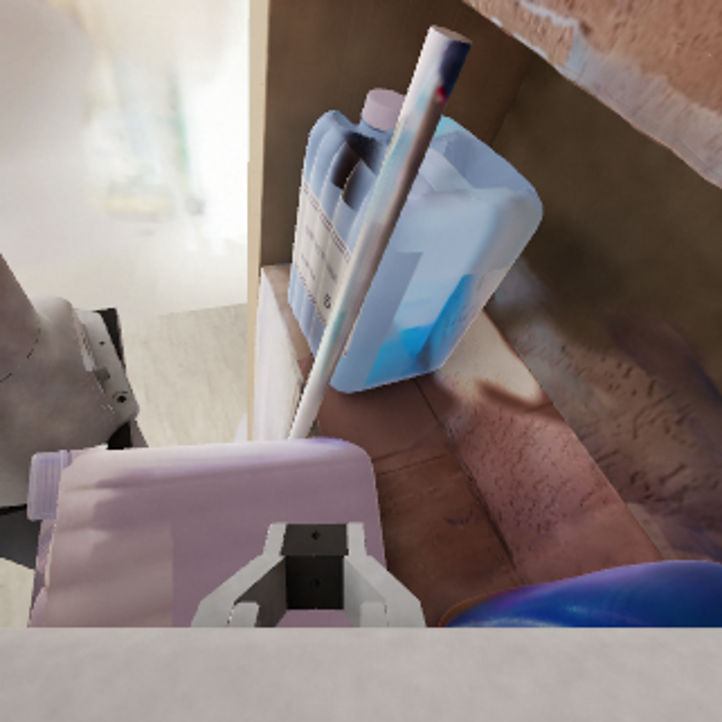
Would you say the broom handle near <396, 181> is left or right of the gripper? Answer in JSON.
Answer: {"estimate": "right"}
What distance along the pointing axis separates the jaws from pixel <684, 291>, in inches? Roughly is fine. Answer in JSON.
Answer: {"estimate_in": 11}
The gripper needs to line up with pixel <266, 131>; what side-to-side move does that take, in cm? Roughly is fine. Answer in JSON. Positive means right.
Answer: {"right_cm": -7}
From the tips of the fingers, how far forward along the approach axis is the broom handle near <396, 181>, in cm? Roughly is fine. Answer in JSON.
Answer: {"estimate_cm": 13}
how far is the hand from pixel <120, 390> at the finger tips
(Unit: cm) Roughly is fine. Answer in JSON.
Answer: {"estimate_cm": 36}
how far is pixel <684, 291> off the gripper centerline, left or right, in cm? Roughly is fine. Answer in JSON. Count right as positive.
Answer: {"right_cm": 34}
